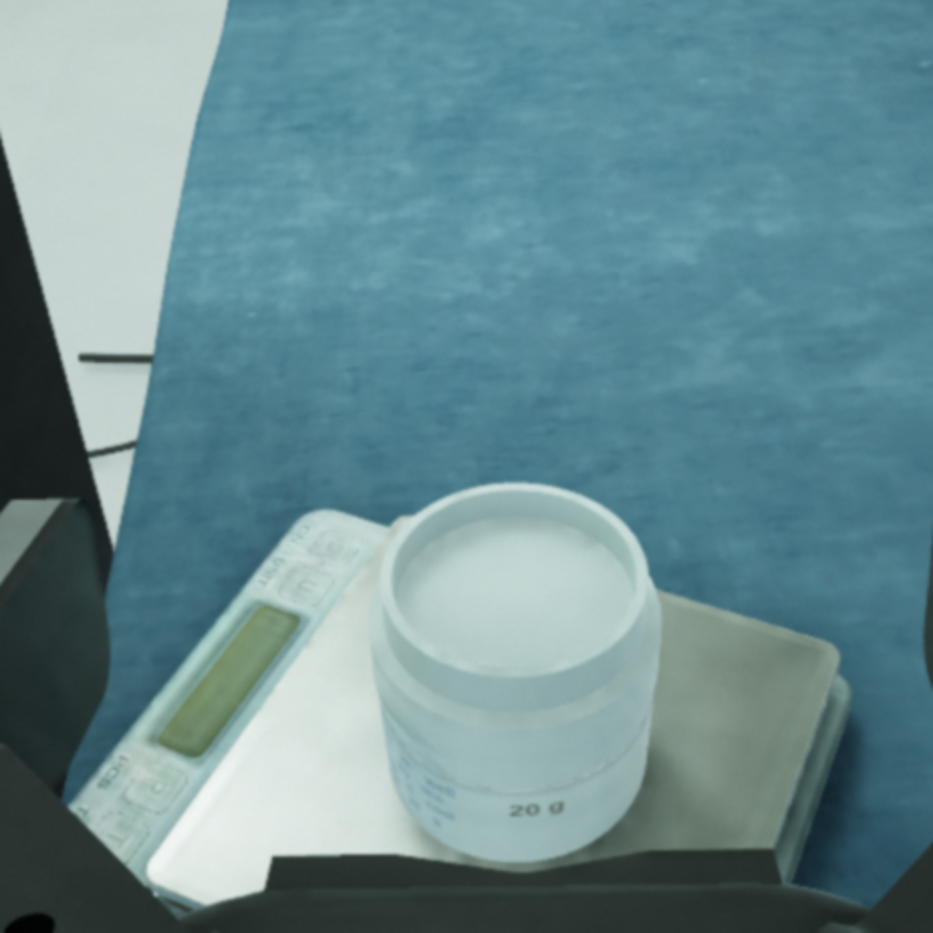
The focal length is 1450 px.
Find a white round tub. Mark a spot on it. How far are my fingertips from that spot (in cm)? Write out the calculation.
Where the fingertips would meet: pixel (516, 554), depth ≈ 15.4 cm
White round tub: pixel (458, 639), depth ≈ 23.5 cm
Ahead = object depth - fingertip depth = 23.5 - 15.4 = 8.1 cm
Right of the fingertips ≈ -0.9 cm
Down from the fingertips ≈ 2.0 cm
Distance = √(ahead² + right² + down²) = √(8.1² + (-0.9)² + 2.0²) = 8.4 cm
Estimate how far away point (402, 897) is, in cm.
8.4
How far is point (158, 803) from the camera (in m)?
0.272
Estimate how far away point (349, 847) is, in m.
0.255
